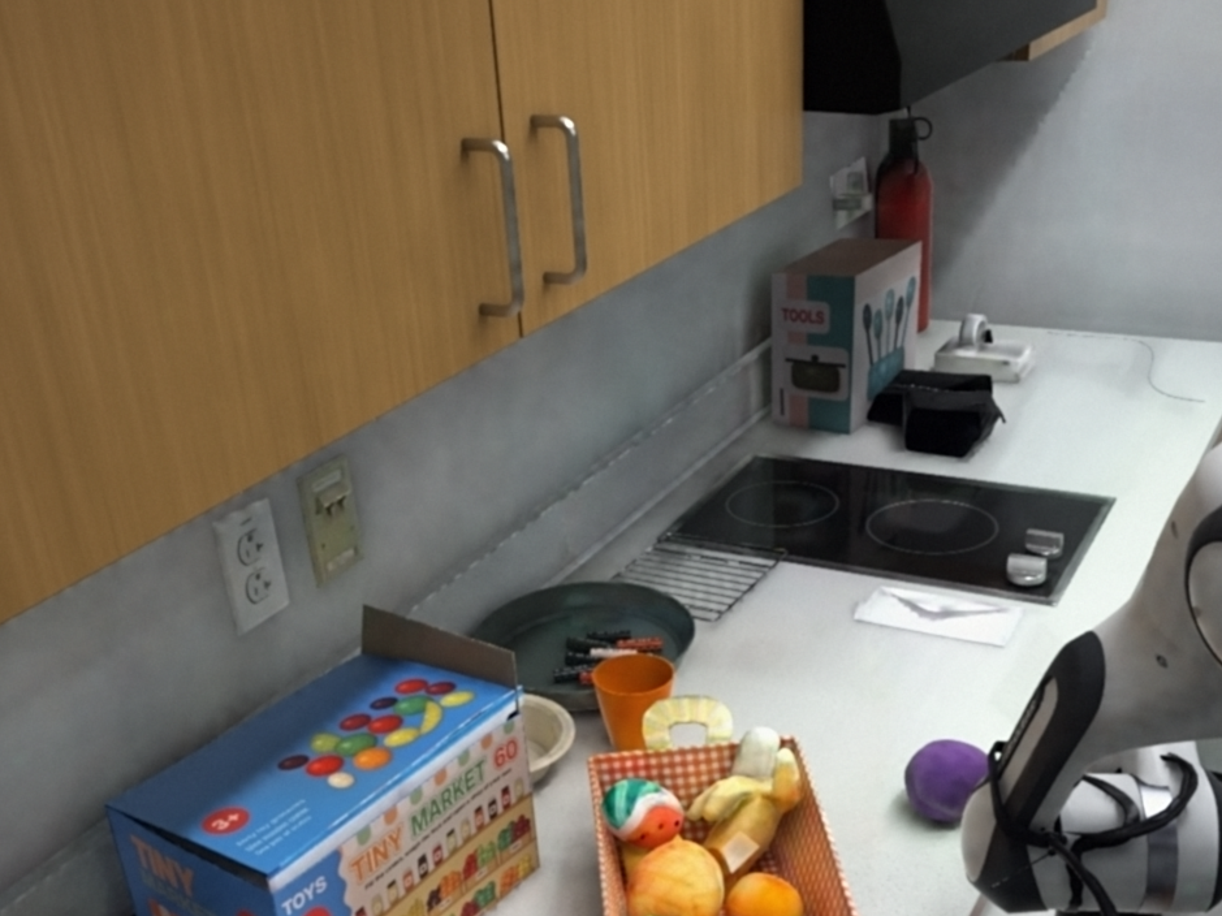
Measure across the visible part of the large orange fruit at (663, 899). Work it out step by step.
True span ≈ 7.4 cm
Edges: (625, 899), (721, 899)
Span in pixels = 721 − 625 = 96 px
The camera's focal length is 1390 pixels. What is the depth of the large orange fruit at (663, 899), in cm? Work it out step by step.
Distance = focal length × true span ÷ span in pixels = 1390 × 7.4 ÷ 96 = 107.1 cm
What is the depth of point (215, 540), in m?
1.232
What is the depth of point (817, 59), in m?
1.229
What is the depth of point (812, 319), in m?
2.007
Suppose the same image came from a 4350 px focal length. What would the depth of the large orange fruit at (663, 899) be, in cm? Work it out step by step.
Distance = focal length × true span ÷ span in pixels = 4350 × 7.4 ÷ 96 = 335.3 cm
